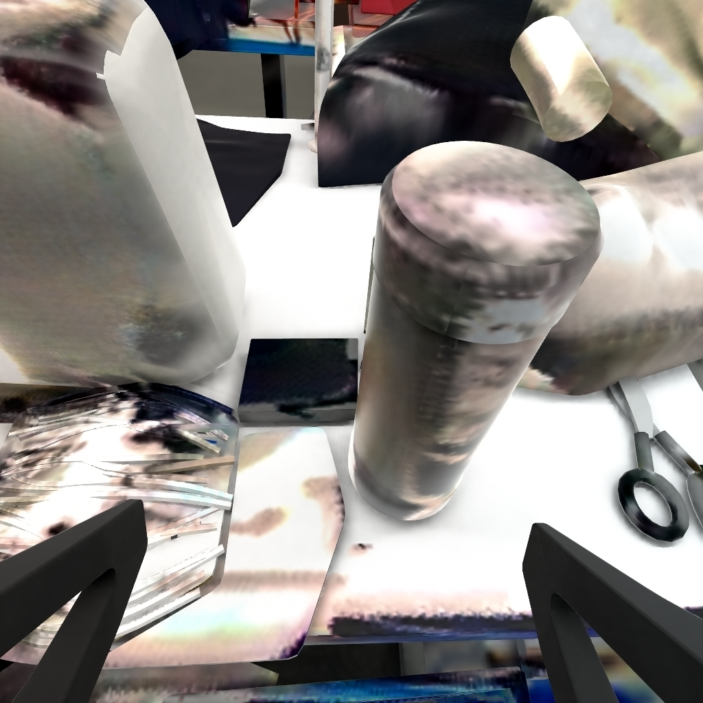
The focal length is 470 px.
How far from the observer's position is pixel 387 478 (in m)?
0.233

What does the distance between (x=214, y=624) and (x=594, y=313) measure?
0.272 meters

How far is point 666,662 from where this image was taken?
65mm

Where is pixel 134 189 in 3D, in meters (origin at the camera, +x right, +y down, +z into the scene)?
(-0.097, -0.073, 0.210)

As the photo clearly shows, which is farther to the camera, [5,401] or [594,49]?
[594,49]

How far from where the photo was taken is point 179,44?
69.1 cm

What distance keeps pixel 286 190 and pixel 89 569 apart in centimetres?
42.5

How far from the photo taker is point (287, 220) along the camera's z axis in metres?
0.432

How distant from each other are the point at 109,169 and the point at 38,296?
83 millimetres

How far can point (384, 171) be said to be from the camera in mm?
465

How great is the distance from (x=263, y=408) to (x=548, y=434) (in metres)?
0.186

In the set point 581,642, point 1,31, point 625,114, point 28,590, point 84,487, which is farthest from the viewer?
point 625,114

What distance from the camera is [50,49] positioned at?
0.570 feet

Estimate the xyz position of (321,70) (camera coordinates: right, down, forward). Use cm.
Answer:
(-2.8, -26.8, 44.7)

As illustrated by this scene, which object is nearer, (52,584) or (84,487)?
(52,584)

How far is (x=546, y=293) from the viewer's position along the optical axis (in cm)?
12.5

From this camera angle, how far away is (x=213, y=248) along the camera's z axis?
0.270 meters
